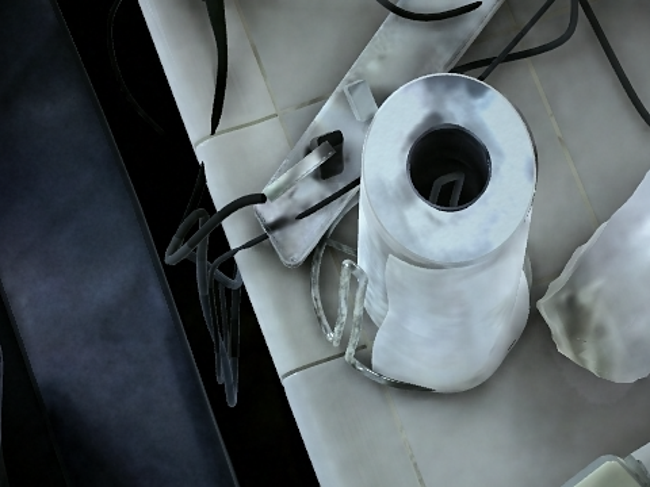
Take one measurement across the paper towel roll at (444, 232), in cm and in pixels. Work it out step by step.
Actual size ≈ 8.8 cm
Endpoints: (358, 227), (527, 237)
Size in the image = sqrt((527 - 358)^2 + (237 - 227)^2) = 169 px
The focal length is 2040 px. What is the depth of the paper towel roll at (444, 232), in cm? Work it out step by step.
Distance = focal length * actual size / size in the image = 2040 * 8.8 / 169 = 106.2 cm
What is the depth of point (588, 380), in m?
1.215
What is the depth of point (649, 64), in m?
1.252
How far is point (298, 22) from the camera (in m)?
1.260
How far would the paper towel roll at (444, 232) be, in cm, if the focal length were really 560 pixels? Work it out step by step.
Distance = focal length * actual size / size in the image = 560 * 8.8 / 169 = 29.2 cm
